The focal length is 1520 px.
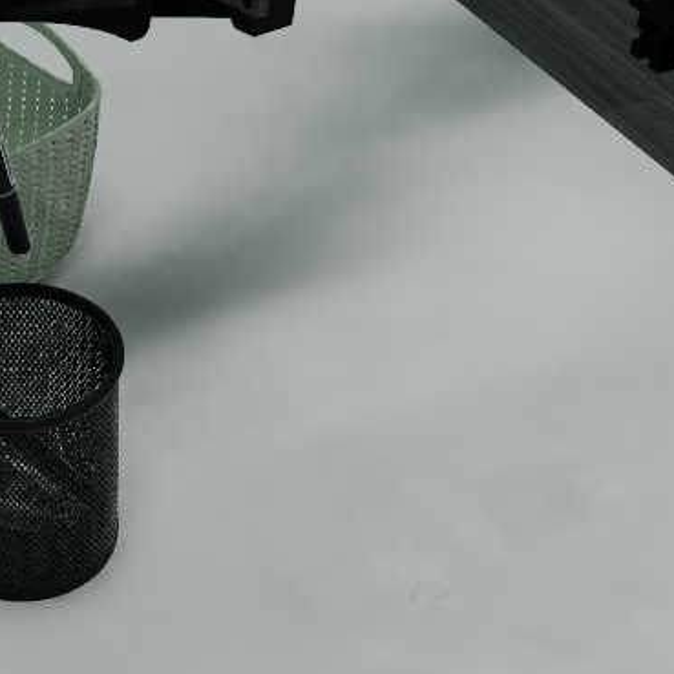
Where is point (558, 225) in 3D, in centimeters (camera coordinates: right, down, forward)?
(12.1, -6.1, 85.7)

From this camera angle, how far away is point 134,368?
0.73 metres

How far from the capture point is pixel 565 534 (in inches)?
26.63

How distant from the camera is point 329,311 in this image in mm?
779

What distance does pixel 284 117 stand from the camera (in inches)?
36.01

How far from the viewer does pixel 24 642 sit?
599mm

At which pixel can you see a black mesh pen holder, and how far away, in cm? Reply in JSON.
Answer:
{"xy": [66, 559], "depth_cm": 60.6}

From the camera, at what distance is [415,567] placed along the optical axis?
25.67 inches

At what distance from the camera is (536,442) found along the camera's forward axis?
2.361 feet

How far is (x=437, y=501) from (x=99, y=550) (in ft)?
0.51

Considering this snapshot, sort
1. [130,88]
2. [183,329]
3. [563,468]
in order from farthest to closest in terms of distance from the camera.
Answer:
1. [130,88]
2. [183,329]
3. [563,468]

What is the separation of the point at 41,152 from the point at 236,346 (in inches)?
5.25

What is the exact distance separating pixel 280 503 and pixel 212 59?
1.250 ft

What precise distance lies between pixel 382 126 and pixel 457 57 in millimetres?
101

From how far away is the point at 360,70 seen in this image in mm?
965

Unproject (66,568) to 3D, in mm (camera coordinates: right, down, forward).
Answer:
(-113, 97, 627)

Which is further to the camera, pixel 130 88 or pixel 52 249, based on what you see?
pixel 130 88

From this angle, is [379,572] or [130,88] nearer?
[379,572]
